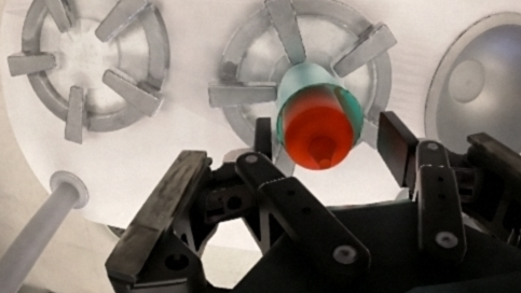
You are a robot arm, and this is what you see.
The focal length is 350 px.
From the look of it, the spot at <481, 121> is thirty-three centimetres from the camera.
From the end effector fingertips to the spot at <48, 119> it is twenty-five centimetres.
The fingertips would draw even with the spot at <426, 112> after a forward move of nine centimetres.
